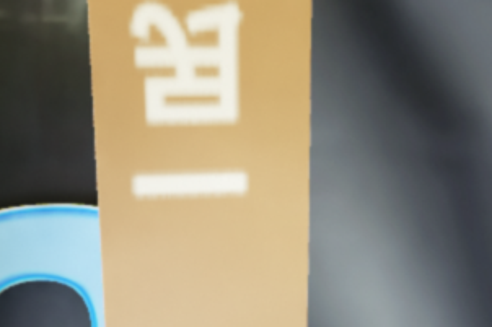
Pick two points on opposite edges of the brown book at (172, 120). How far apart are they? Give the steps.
Real size ≈ 4.0 cm
Edge pixels: (94, 120), (309, 120)
Apparent size = 309 − 94 = 215 px
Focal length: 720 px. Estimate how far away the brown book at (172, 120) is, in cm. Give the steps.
Depth = focal length × real size ÷ apparent size = 720 × 4.0 ÷ 215 = 13.4 cm
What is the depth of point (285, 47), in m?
0.134
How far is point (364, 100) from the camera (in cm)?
74.4
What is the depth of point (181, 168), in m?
0.136
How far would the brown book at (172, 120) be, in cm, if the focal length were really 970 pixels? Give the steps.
Depth = focal length × real size ÷ apparent size = 970 × 4.0 ÷ 215 = 18.0 cm
